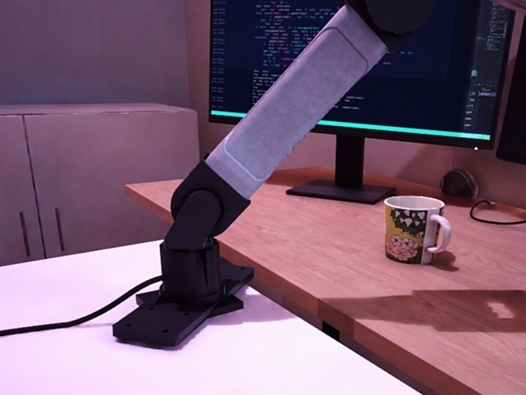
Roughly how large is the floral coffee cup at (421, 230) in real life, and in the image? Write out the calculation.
Actual span ≈ 9.4 cm
Endpoints: (384, 230), (451, 230)
Apparent span = 451 - 384 = 67 px
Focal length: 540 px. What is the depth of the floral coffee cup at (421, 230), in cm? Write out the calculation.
Distance from the camera = focal length · actual span / apparent span = 540 · 9.4 / 67 = 75.8 cm
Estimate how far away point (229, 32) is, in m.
1.13
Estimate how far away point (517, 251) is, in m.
0.80
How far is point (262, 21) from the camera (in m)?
1.09
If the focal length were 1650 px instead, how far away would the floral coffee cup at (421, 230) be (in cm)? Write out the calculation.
Distance from the camera = focal length · actual span / apparent span = 1650 · 9.4 / 67 = 231.5 cm
